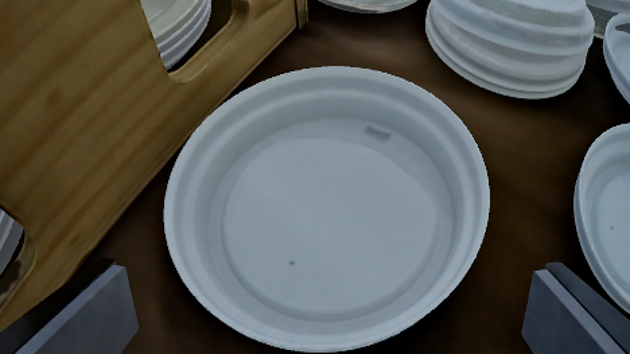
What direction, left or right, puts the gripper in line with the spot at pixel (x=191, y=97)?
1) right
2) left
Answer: 2)
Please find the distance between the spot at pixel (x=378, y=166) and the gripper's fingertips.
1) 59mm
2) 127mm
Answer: 1)
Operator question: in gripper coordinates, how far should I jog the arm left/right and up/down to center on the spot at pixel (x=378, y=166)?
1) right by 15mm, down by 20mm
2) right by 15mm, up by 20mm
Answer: 2)
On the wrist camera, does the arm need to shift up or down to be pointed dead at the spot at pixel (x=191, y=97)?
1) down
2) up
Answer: 2)
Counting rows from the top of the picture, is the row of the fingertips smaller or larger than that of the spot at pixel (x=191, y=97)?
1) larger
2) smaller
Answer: 1)
